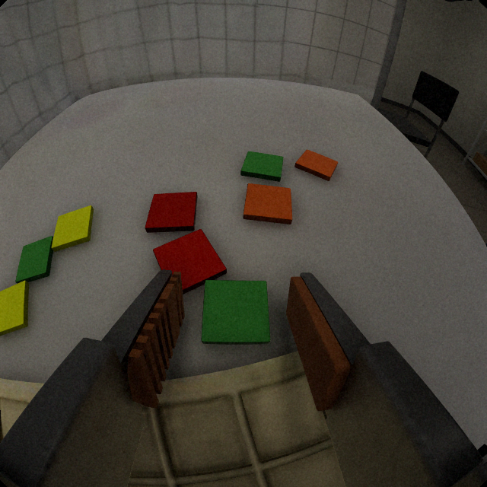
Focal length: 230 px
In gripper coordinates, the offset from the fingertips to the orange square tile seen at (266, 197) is 1.7 centimeters to the right, 2.4 centimeters up and 6.1 centimeters forward.
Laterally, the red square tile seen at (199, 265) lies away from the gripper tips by 1.5 centimeters to the left.
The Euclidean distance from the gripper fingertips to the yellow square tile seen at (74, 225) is 10.1 centimeters.
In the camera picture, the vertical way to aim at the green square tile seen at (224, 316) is down.
